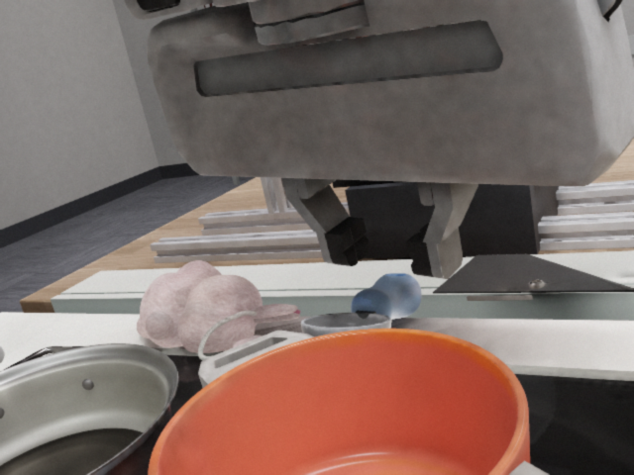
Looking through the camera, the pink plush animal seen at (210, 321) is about 0.292 m away.
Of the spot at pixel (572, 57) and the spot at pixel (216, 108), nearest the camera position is the spot at pixel (572, 57).
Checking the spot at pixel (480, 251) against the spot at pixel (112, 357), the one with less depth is the spot at pixel (112, 357).
